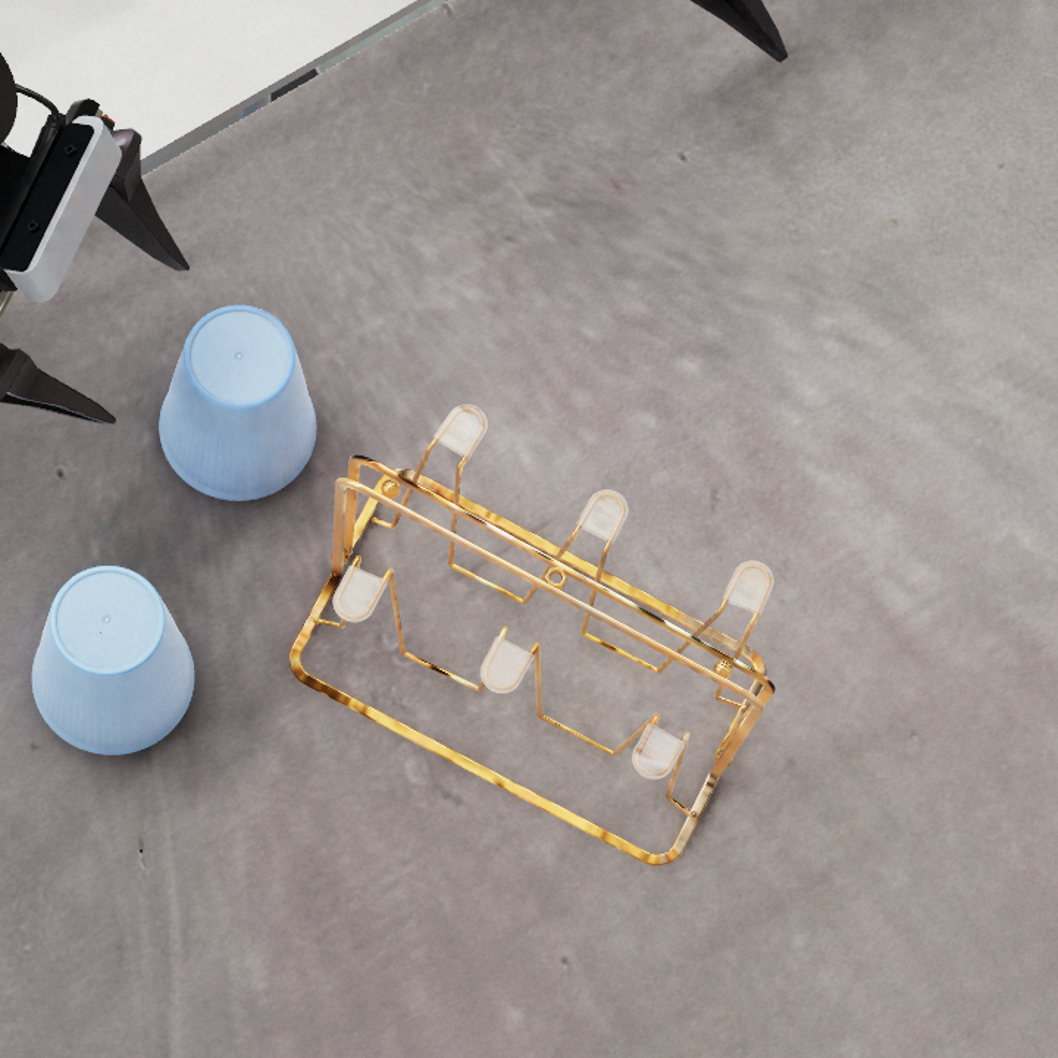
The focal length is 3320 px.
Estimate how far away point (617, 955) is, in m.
1.71
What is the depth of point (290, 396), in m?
1.68
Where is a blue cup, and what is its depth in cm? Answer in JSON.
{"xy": [266, 437], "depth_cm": 169.9}
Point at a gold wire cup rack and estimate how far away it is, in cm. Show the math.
Position in the image: (653, 758)
Endpoints: (333, 515), (747, 734)
Span in pixels = sqrt((747 - 333)**2 + (734 - 515)**2) = 468 px
Actual span ~ 23.9 cm
Depth = focal length * actual span / span in pixels = 3320 * 23.9 / 468 = 169.5 cm
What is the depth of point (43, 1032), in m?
1.66
